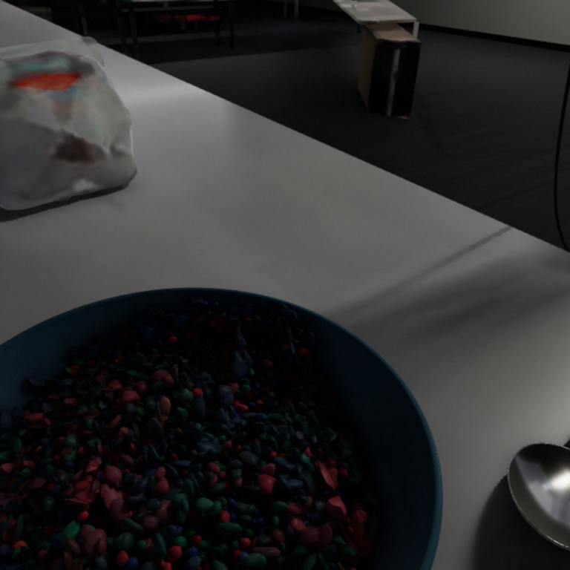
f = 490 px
Can you tell how far the spot at pixel (528, 432) is from the camera?
=> Close to 26 cm.
Guess how far the spot at pixel (482, 444) is from the lens.
=> Roughly 25 cm from the viewpoint.
Which is nearest the camera out of the spot at pixel (470, 510) and the spot at pixel (513, 278)?
=> The spot at pixel (470, 510) is closest.
In terms of depth, which comes first from the camera: the spot at pixel (196, 554) or the spot at pixel (128, 379)?
=> It looks like the spot at pixel (196, 554) is nearer.
The spot at pixel (374, 507) is less than 10 cm from camera, true? True or false?
=> false
